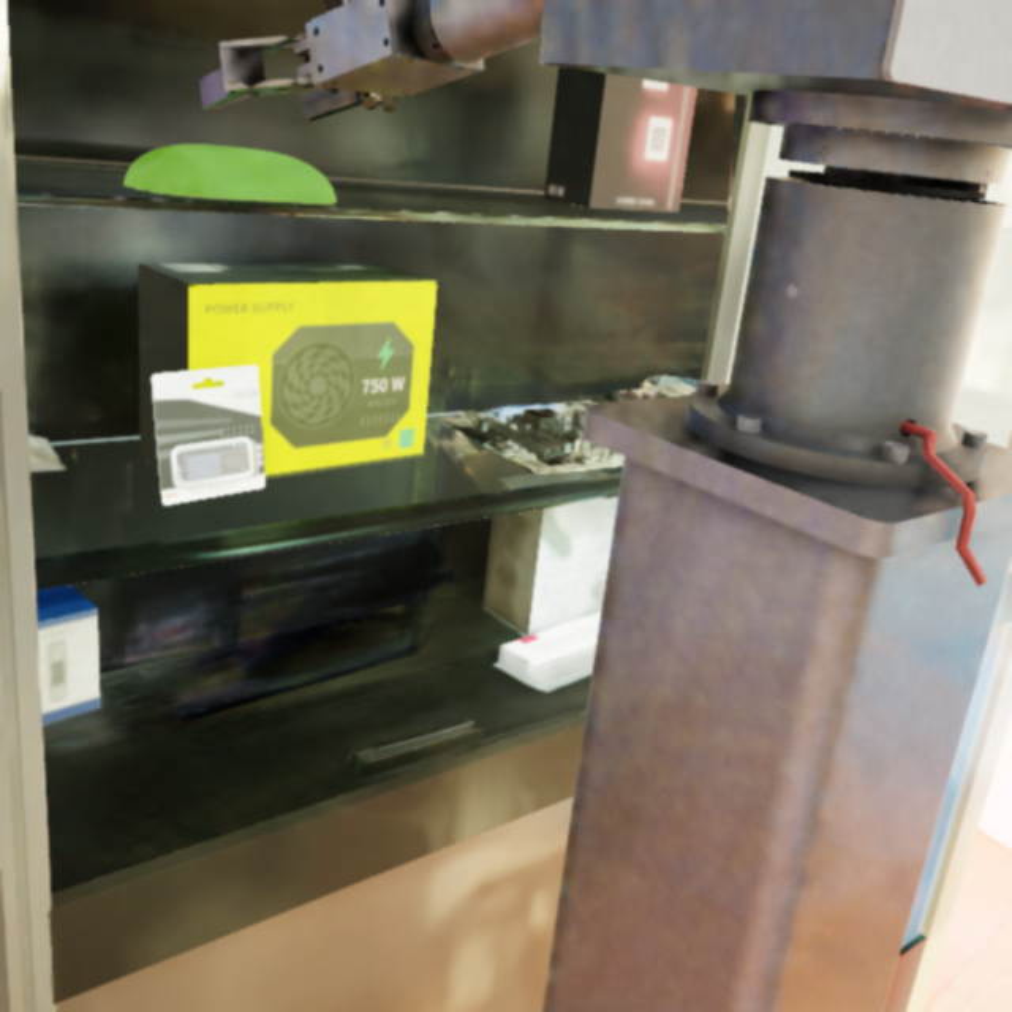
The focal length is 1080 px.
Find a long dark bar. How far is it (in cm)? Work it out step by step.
Pixel: (430, 743)
Edges: (351, 766), (482, 729)
Size in the image = √((482 - 351)² + (766 - 729)²) = 136 px
Actual size ≈ 13.7 cm
Distance from the camera = focal length × actual size / size in the image = 1080 × 13.7 / 136 = 108.8 cm
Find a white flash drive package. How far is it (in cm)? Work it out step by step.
Pixel: (230, 445)
Edges: (204, 368), (215, 496)
Size in the image = √((215 - 204)² + (496 - 368)²) = 128 px
Actual size ≈ 11.0 cm
Distance from the camera = focal length × actual size / size in the image = 1080 × 11.0 / 128 = 92.8 cm
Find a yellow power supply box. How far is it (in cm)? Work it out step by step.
Pixel: (332, 345)
Edges: (286, 264), (288, 475)
Size in the image = √((288 - 286)² + (475 - 264)²) = 211 px
Actual size ≈ 19.5 cm
Distance from the camera = focal length × actual size / size in the image = 1080 × 19.5 / 211 = 99.8 cm
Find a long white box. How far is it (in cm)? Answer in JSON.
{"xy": [546, 655], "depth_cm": 122.2}
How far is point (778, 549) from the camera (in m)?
0.450
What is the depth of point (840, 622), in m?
0.436
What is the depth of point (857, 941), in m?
0.542
